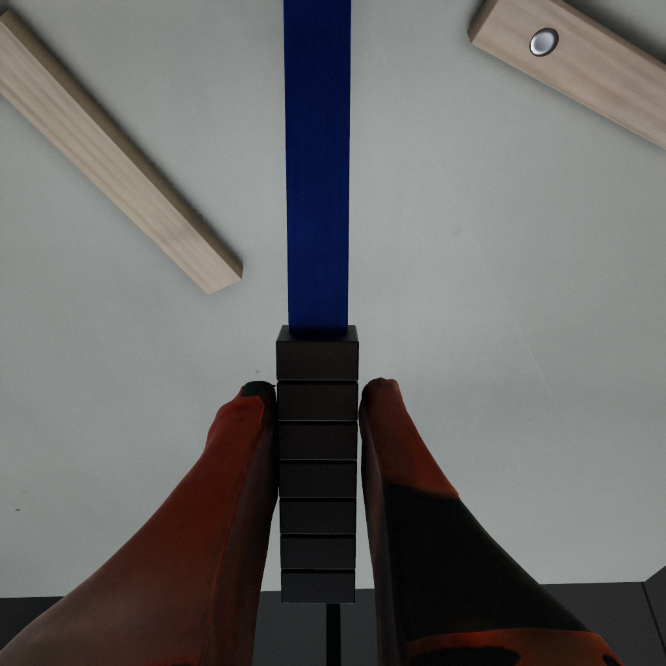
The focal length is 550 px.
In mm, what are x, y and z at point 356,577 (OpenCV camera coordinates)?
(23, 244, 553)

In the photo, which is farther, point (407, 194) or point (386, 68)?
point (407, 194)

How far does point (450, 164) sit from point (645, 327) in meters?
0.134

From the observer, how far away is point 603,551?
0.498 meters

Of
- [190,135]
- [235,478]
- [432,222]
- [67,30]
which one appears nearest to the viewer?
[235,478]

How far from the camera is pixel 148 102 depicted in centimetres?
16.8

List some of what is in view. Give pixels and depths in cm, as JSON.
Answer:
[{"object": "plain wooden stick", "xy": [38, 69], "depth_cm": 15.3}]

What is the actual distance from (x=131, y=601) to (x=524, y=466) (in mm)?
337

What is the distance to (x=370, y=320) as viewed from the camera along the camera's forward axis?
0.248m

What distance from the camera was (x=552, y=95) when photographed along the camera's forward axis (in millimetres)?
167

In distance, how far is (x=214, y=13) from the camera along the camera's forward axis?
0.149 m

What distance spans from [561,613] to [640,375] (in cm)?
25.4

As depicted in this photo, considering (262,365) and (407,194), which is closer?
(407,194)

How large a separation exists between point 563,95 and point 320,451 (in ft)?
0.433

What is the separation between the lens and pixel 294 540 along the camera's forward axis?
117mm

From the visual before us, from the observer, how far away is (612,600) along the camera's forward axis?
1.409 metres

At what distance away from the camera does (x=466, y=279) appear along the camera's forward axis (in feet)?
0.749

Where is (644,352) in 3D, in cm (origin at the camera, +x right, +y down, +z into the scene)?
(15.0, 1.0, 26.8)
